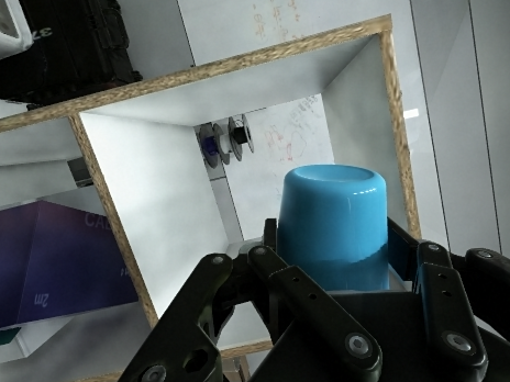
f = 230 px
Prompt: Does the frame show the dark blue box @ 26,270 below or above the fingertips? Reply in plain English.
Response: The dark blue box @ 26,270 appears below the fingertips in the frame.

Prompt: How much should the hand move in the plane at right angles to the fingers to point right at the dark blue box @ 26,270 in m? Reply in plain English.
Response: Aiming the tool tip at the dark blue box @ 26,270 without moving forward requires 0.305 m to the left and 0.088 m down.

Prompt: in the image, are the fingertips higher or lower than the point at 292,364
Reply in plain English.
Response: The fingertips are higher in the image.

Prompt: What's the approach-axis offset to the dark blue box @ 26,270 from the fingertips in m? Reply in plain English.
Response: The fingertips would draw level with the dark blue box @ 26,270 after a forward move of 0.079 m.

